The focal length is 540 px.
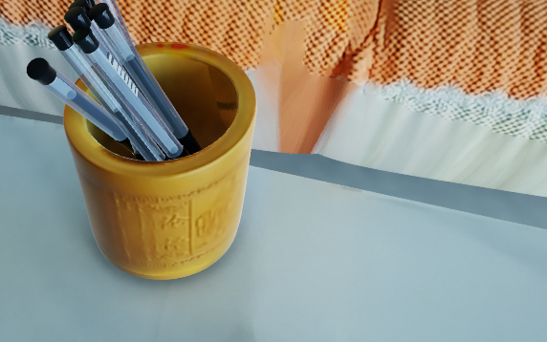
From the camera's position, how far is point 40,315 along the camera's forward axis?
319 mm

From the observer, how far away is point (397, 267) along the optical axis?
0.362 metres

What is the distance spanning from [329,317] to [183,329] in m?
0.090

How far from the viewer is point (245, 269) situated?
35.0 centimetres

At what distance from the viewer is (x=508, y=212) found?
982 millimetres

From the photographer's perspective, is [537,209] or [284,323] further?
[537,209]

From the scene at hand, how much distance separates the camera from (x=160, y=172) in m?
0.252

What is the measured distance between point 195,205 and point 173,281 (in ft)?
0.270

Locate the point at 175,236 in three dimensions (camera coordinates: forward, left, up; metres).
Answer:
(0.296, 0.054, -0.036)

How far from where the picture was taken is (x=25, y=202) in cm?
36.3

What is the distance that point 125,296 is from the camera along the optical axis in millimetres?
331

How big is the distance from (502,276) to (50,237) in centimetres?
30.1

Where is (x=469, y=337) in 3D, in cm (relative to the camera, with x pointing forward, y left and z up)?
(33.8, -12.1, -10.4)

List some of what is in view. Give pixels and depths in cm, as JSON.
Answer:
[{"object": "clear pen", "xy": [86, 36], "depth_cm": 23.4}]

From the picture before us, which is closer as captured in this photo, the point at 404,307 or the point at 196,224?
the point at 196,224

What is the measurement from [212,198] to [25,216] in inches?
5.99

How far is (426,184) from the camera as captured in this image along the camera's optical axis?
3.283ft

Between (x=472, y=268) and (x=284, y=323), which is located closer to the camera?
(x=284, y=323)
